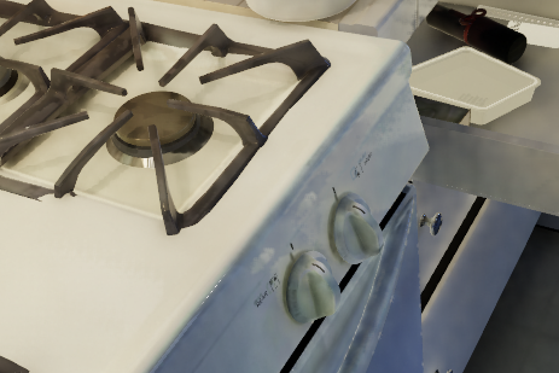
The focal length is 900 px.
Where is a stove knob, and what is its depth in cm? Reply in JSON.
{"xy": [321, 290], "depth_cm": 69.0}
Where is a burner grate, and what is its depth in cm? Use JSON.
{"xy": [94, 71], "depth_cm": 87.4}
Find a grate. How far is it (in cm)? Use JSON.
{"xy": [48, 17], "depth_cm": 98.2}
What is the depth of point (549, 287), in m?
1.774
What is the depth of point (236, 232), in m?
0.653
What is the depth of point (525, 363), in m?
1.643
